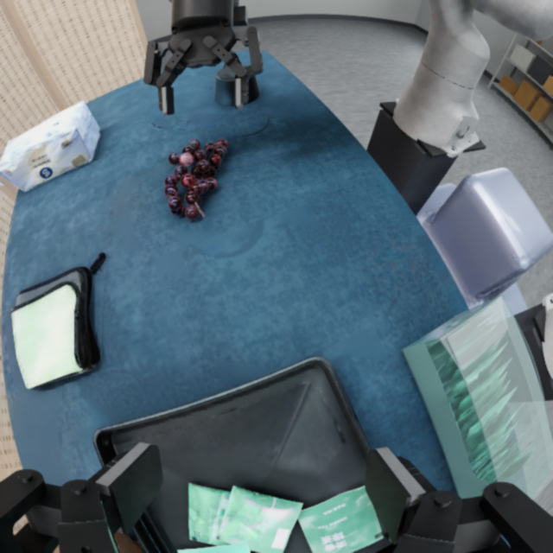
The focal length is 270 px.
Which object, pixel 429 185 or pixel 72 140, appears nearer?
pixel 72 140

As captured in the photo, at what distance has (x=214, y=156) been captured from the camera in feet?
1.16

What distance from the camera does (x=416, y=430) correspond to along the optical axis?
0.25 metres

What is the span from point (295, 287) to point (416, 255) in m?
0.17

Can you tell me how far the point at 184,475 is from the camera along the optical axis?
228 millimetres

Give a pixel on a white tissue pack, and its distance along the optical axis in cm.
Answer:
(49, 138), 32.5 cm

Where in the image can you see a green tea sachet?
[204,526]

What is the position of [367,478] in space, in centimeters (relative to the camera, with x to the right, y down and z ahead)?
(3.7, 8.2, 8.4)

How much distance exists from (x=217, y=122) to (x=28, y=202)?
1.386ft

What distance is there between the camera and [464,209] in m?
0.41

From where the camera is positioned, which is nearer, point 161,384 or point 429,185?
point 161,384

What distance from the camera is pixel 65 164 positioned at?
1.255ft

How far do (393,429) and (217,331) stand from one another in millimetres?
230

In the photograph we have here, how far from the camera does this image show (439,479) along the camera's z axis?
222mm

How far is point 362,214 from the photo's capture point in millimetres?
354

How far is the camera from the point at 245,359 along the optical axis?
0.28 meters

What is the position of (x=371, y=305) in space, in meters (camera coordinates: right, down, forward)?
(0.113, 0.034, 0.306)

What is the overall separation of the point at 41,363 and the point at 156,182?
0.31 metres

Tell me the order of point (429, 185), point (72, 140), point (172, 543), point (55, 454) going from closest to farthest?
1. point (172, 543)
2. point (55, 454)
3. point (72, 140)
4. point (429, 185)
